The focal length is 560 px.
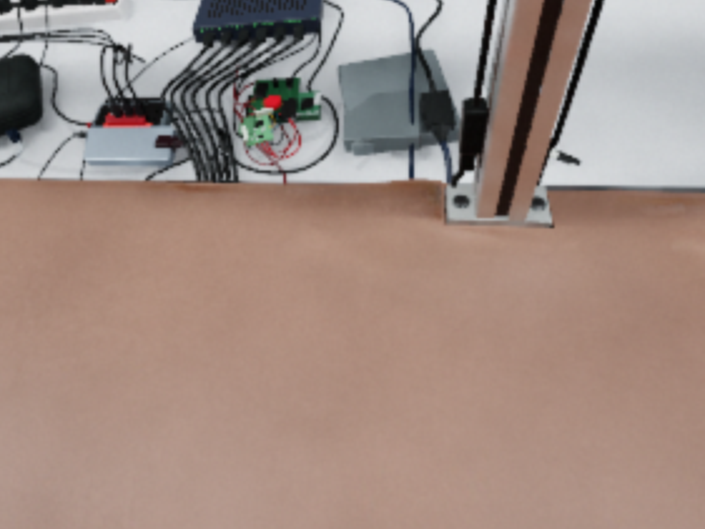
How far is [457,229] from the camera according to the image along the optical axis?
0.529 m

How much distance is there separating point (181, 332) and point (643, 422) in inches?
13.47

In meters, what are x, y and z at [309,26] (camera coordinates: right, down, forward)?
(-0.062, -0.306, 0.680)

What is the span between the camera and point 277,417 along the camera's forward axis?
46.0 centimetres

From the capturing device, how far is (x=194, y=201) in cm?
56.4

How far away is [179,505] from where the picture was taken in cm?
43.0

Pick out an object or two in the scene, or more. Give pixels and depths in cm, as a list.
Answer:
- grey box [385, 124]: 57.6 cm
- black pouch [16, 96]: 59.7 cm

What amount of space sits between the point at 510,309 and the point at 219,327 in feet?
0.777

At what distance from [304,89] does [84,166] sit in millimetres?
278

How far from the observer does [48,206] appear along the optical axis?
0.568 meters

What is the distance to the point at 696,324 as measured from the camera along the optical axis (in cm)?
49.3

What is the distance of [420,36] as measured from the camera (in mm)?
657

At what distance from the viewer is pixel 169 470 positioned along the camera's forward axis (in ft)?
1.446

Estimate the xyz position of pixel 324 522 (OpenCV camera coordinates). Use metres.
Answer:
(-0.031, 0.170, 0.427)
